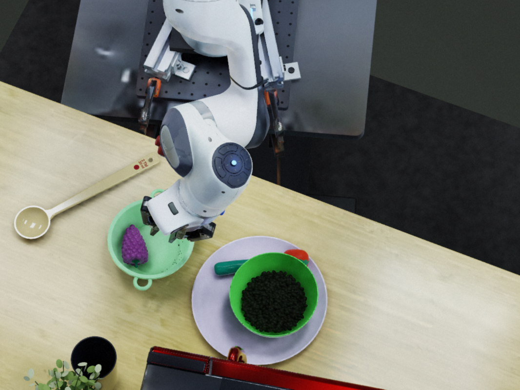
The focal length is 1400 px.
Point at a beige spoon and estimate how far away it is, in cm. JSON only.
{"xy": [25, 224], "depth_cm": 259.1}
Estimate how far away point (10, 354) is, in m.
2.50
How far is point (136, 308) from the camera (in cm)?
253.8
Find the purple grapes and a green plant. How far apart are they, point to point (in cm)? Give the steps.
Purple grapes: pixel (138, 251), depth: about 253.7 cm
Green plant: pixel (72, 379), depth: about 234.1 cm
Difference across the image: about 22.3 cm
Depth difference = 253.7 - 234.1 = 19.6 cm
Straight-line distance = sqrt(difference across the image^2 + depth difference^2) = sqrt(22.3^2 + 19.6^2) = 29.7 cm
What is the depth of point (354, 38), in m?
2.82
